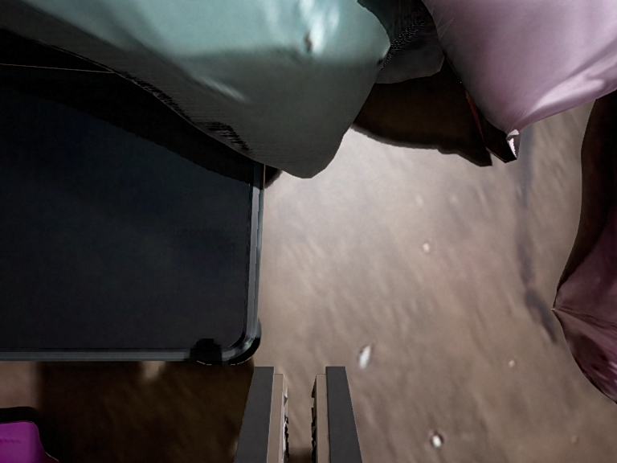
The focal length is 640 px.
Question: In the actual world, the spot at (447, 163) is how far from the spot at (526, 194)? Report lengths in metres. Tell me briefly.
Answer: Around 0.030 m.

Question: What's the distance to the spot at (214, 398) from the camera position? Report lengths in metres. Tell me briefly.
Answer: I'd estimate 0.200 m.

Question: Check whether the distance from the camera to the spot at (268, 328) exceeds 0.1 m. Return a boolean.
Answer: true

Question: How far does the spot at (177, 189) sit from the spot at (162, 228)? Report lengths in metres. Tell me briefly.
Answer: ~0.012 m

